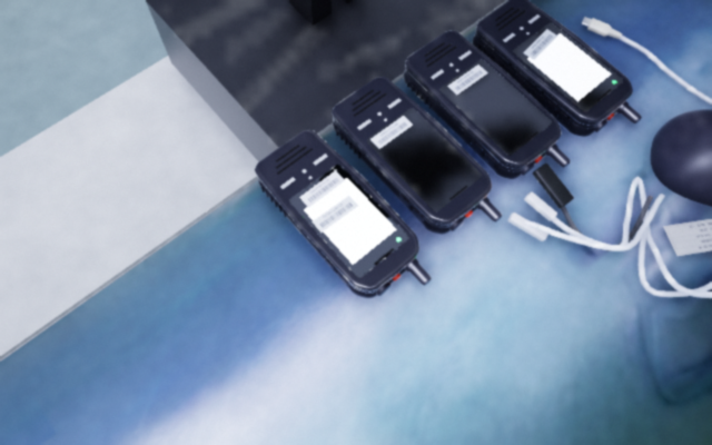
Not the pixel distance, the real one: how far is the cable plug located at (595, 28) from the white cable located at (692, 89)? 9.1 cm
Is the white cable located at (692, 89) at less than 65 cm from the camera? yep
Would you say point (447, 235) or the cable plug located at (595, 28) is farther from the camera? the cable plug located at (595, 28)
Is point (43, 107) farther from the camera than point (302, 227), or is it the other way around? point (43, 107)
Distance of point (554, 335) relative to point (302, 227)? 18.4 cm
